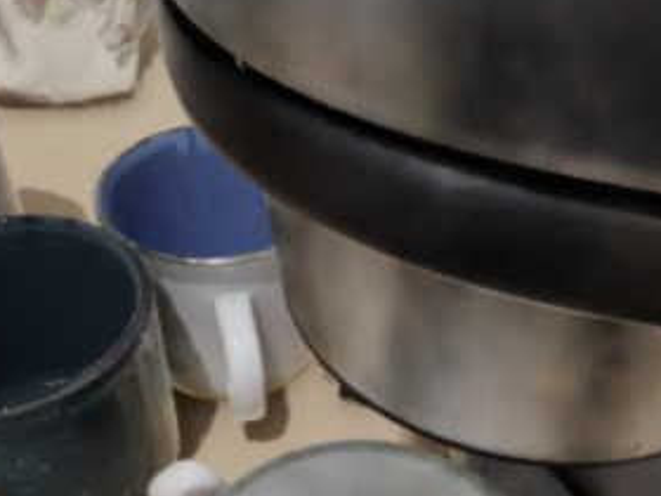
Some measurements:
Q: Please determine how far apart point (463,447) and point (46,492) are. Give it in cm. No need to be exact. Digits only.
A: 22
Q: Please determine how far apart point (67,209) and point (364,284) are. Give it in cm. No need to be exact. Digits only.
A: 42
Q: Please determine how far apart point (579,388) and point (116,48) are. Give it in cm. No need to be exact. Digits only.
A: 54
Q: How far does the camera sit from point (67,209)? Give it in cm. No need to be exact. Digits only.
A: 47
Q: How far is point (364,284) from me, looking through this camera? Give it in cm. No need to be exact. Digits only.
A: 8
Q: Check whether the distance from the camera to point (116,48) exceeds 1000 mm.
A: no
